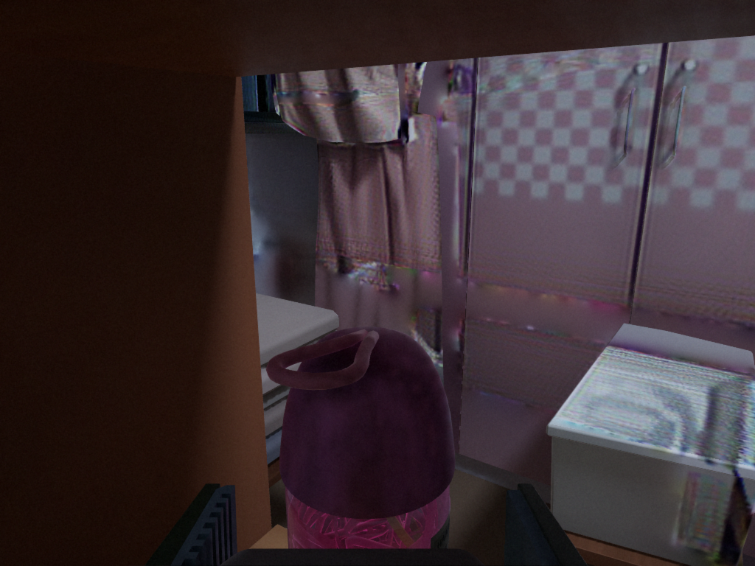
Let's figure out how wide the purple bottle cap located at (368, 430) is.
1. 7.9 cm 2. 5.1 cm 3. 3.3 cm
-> 3
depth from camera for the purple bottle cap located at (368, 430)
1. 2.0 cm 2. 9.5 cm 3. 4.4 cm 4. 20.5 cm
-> 2
